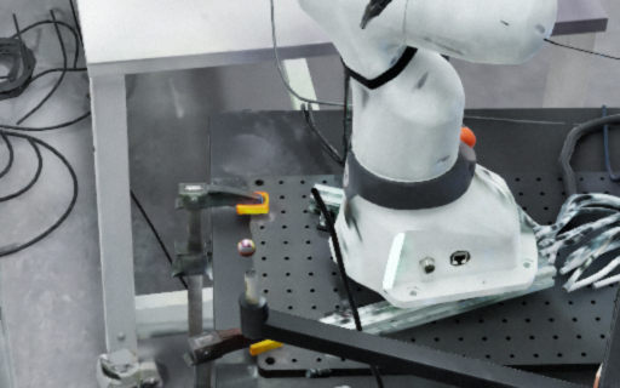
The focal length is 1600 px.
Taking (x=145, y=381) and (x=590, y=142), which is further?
(x=145, y=381)

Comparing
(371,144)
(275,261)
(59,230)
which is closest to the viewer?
(371,144)

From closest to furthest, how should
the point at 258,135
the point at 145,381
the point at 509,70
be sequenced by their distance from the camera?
the point at 258,135 → the point at 145,381 → the point at 509,70

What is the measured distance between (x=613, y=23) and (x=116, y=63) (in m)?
1.695

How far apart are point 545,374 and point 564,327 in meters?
0.062

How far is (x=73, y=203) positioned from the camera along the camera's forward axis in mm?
3072

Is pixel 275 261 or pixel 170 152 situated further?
pixel 170 152

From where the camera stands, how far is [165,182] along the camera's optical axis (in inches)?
123.77

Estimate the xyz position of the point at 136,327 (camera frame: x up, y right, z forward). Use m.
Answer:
(-0.219, -0.284, 2.609)

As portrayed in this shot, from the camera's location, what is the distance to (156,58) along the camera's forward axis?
2.227 meters

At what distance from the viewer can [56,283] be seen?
292.5 centimetres

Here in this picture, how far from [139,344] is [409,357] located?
1.705 m

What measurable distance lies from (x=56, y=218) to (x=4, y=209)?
0.105 meters

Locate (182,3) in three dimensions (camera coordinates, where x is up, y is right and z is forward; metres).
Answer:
(0.278, -0.186, 2.325)

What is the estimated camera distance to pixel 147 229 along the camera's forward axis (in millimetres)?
3040

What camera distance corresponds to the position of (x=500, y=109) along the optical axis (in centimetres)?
200.3

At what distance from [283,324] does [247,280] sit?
4.8cm

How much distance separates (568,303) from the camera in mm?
1735

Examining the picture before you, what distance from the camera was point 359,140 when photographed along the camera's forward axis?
5.253ft

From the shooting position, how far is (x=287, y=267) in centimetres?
176.0

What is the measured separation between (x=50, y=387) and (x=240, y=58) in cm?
79.0

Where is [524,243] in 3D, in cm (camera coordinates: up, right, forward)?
(-5.3, 23.3, 172.8)
